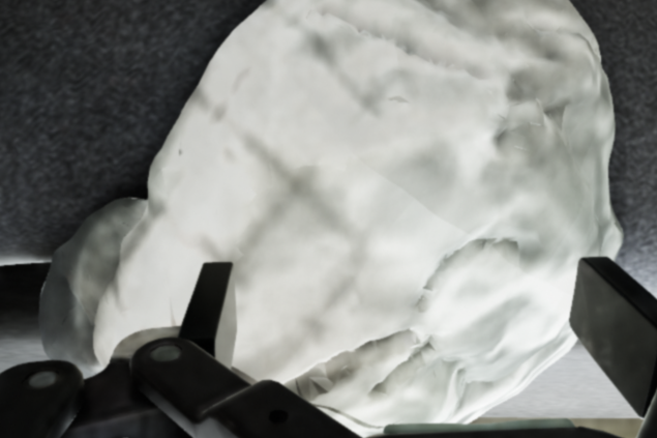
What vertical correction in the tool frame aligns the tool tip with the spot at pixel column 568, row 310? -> Around 46 millimeters down, I think.
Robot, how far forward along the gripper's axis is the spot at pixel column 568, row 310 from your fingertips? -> Around 54 millimeters forward.
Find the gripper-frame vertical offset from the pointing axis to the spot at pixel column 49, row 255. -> Go 39 millimeters down.
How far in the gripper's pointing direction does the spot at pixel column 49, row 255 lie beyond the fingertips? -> 105 millimeters.
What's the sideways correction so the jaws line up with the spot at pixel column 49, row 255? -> It comes to 134 millimeters left.
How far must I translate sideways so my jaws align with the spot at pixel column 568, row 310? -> It's 76 millimeters right.
